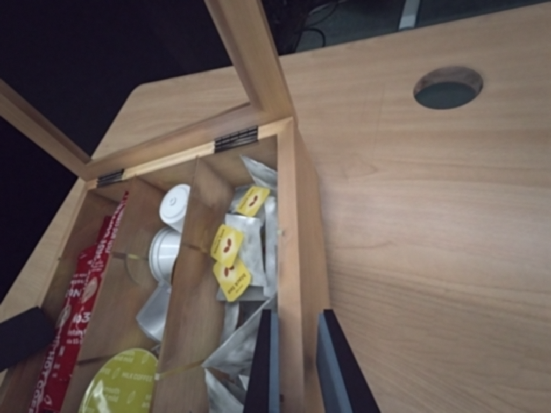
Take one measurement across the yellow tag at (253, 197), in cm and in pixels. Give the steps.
Actual size ≈ 2.5 cm
Opposite edges: (243, 214), (261, 187)
Size in the image = √((261 - 243)² + (214 - 187)²) = 32 px
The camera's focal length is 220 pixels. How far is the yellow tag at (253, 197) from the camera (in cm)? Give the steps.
Depth = focal length · actual size / size in the image = 220 · 2.5 / 32 = 17.2 cm
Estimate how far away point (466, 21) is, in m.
0.213
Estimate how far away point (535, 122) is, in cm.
15.8
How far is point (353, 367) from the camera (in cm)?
7.0
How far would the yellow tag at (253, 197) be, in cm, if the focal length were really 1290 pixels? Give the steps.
Depth = focal length · actual size / size in the image = 1290 · 2.5 / 32 = 100.8 cm
